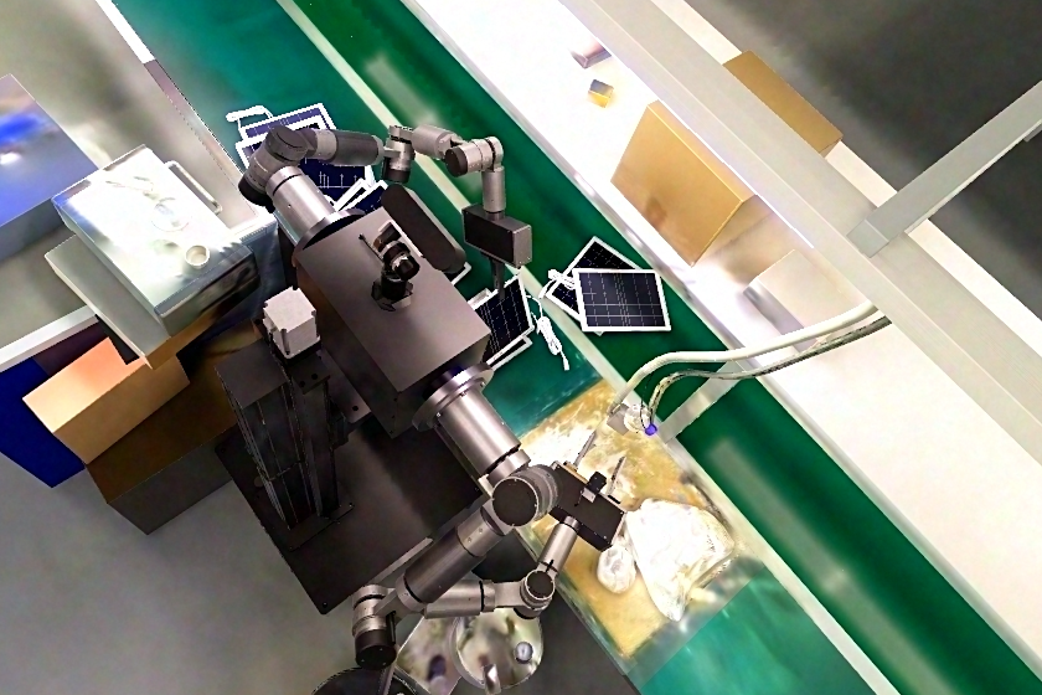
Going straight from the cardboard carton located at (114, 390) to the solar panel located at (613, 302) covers 1.1 metres.
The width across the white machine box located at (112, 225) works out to 0.3 metres.
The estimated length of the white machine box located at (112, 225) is 0.4 metres.
